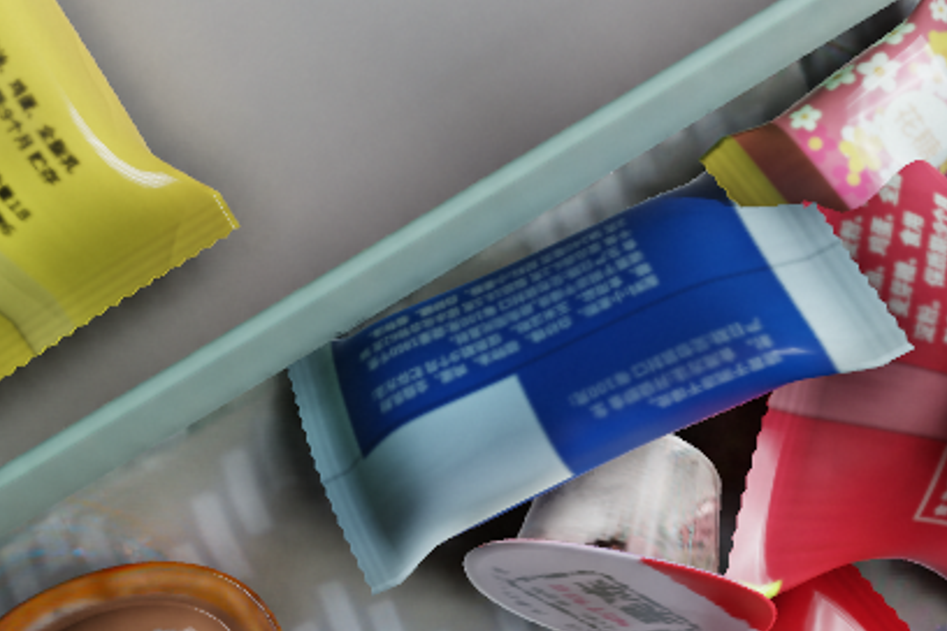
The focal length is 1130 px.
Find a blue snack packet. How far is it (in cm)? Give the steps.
Position in the image: (418, 397)
Edges: (321, 482), (842, 245)
Size in pixels = √((842 − 321)² + (482 − 245)²) = 572 px
Real size ≈ 8.7 cm
Distance = focal length × real size / size in pixels = 1130 × 8.7 / 572 = 17.2 cm
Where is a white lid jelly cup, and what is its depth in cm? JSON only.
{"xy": [599, 544], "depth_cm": 15.8}
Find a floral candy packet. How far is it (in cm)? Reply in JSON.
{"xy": [938, 54], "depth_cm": 17.5}
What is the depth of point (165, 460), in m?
0.19
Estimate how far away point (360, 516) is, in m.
0.17
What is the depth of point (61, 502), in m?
0.19
